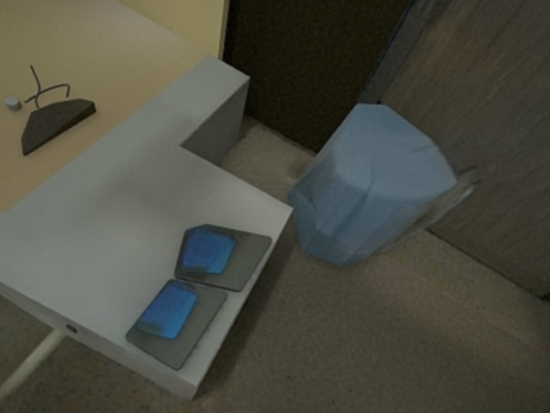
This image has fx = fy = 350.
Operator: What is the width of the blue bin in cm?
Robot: roughly 50.3 centimeters
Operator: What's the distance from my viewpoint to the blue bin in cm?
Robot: roughly 96.0 centimeters
